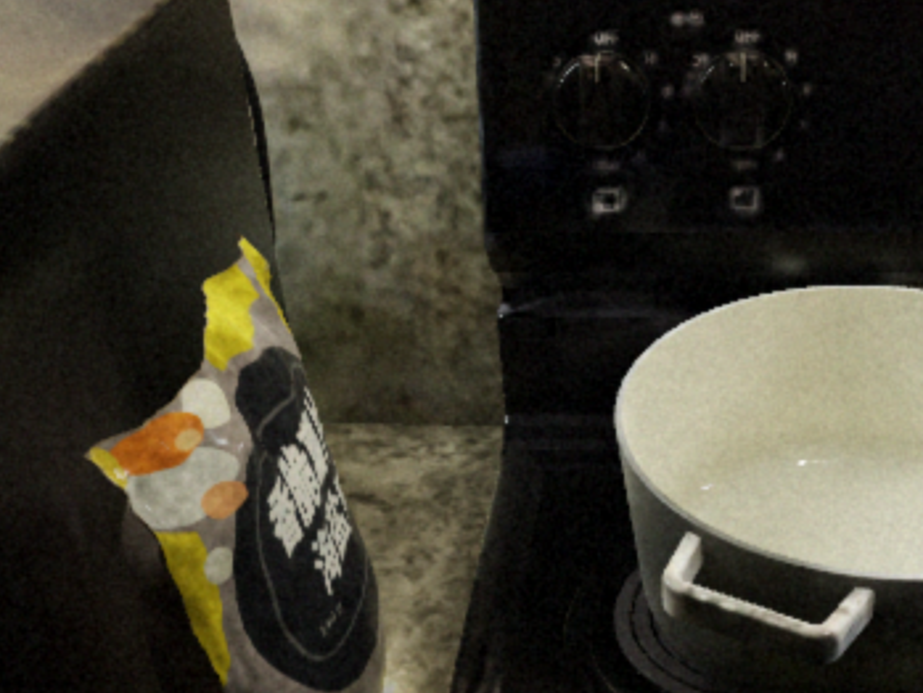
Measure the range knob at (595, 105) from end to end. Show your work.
Actual span ~ 5.1 cm
Endpoints: (567, 134), (637, 65)
Span in the image = sqrt((637 - 567)**2 + (134 - 65)**2) = 98 px
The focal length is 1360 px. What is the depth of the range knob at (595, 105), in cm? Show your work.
Depth = focal length * actual span / span in the image = 1360 * 5.1 / 98 = 70.8 cm
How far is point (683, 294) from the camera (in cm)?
80.7
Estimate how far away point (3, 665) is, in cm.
52.8
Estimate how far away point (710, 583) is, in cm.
58.7
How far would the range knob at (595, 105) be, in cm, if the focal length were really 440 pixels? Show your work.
Depth = focal length * actual span / span in the image = 440 * 5.1 / 98 = 22.9 cm
